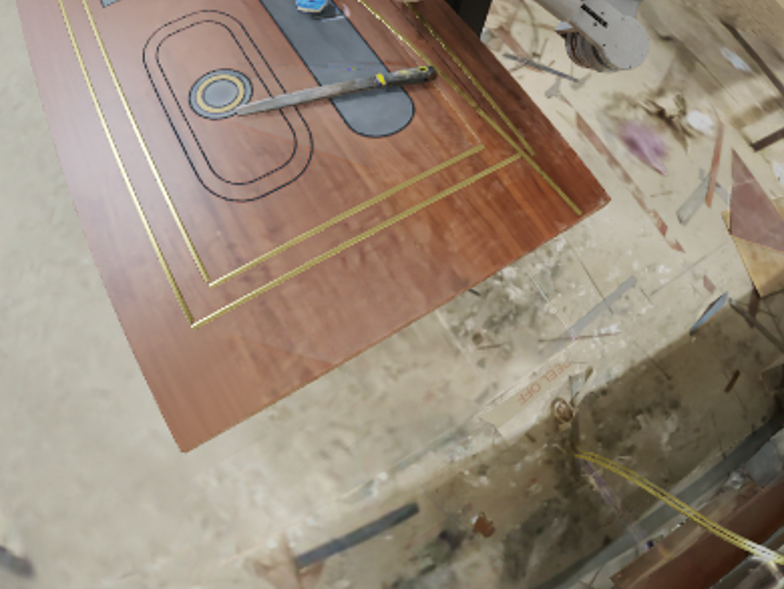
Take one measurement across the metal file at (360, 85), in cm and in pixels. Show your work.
Physical span ~ 38.4 cm
Opposite edges: (235, 108), (436, 72)
Apparent span = sqrt((436 - 235)**2 + (108 - 72)**2) = 204 px
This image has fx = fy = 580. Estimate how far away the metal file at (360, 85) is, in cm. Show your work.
Distance from the camera = focal length * physical span / apparent span = 580 * 38.4 / 204 = 109.2 cm
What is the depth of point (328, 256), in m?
0.93
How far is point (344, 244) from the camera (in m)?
0.94
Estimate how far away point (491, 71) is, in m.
1.11
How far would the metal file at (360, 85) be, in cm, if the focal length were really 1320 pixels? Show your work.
Distance from the camera = focal length * physical span / apparent span = 1320 * 38.4 / 204 = 248.5 cm
